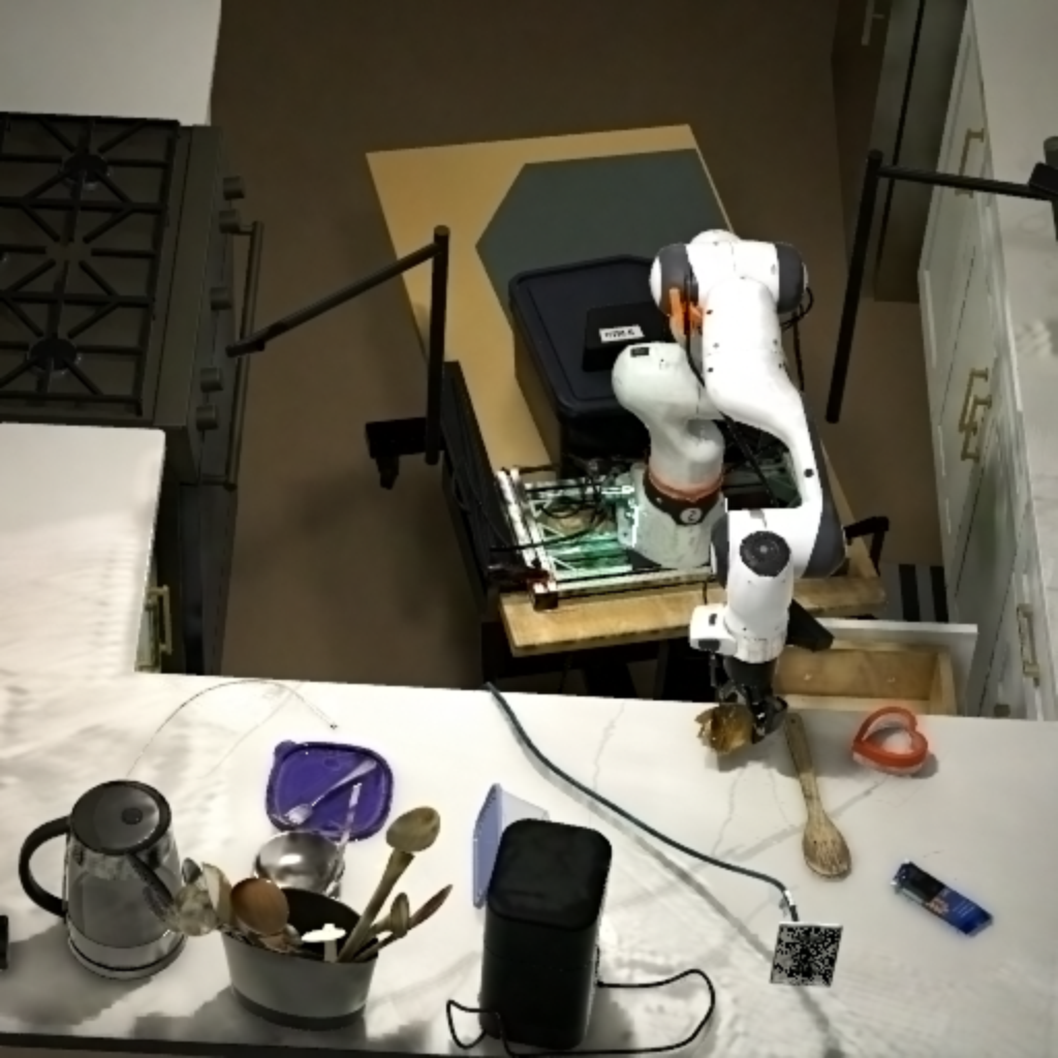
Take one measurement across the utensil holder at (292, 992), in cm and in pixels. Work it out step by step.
Actual size ~ 18.1 cm
Edges: (229, 977), (367, 994)
Apparent size = sqrt((367 - 229)**2 + (994 - 977)**2) = 139 px
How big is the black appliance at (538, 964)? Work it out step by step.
Actual size ~ 29.9 cm
Edges: (529, 1045), (555, 822)
Apparent size = sqrt((555 - 529)**2 + (1045 - 822)**2) = 225 px
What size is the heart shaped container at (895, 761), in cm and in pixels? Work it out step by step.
Actual size ~ 10.0 cm
Edges: (861, 725), (925, 757)
Apparent size = sqrt((925 - 861)**2 + (757 - 725)**2) = 72 px
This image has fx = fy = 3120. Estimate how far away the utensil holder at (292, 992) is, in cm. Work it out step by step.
Distance from the camera = focal length * actual size / apparent size = 3120 * 18.1 / 139 = 406.3 cm
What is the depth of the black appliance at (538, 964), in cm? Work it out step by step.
Distance from the camera = focal length * actual size / apparent size = 3120 * 29.9 / 225 = 414.6 cm
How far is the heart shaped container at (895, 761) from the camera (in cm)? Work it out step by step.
Distance from the camera = focal length * actual size / apparent size = 3120 * 10.0 / 72 = 433.3 cm
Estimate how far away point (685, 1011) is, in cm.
408.5
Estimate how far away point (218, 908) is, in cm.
383.0
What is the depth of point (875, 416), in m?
6.30
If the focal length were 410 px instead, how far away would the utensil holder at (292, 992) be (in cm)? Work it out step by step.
Distance from the camera = focal length * actual size / apparent size = 410 * 18.1 / 139 = 53.4 cm
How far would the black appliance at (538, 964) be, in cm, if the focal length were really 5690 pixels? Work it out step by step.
Distance from the camera = focal length * actual size / apparent size = 5690 * 29.9 / 225 = 756.1 cm
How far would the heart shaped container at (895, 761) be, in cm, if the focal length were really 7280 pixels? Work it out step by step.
Distance from the camera = focal length * actual size / apparent size = 7280 * 10.0 / 72 = 1011.1 cm
